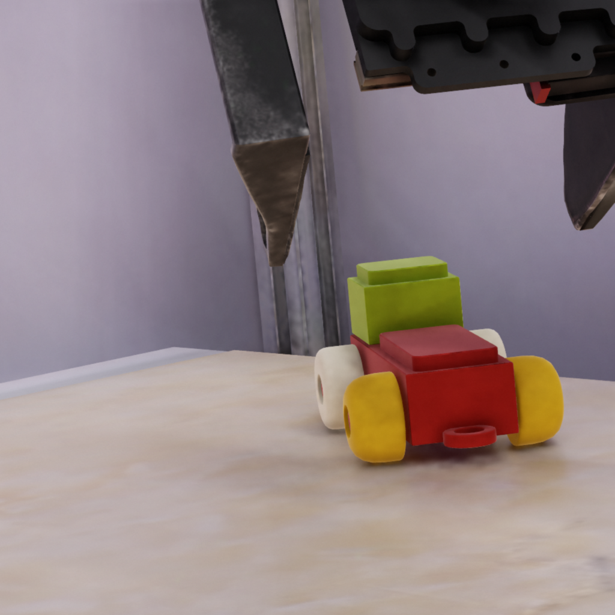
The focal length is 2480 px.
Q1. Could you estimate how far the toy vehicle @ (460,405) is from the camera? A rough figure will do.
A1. About 74 centimeters

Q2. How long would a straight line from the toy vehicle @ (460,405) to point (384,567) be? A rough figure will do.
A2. About 13 centimeters

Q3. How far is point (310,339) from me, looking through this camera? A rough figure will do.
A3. About 106 centimeters

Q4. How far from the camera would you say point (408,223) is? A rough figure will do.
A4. About 103 centimeters

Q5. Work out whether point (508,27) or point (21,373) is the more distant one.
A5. Point (21,373)

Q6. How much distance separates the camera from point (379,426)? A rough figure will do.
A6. About 74 centimeters

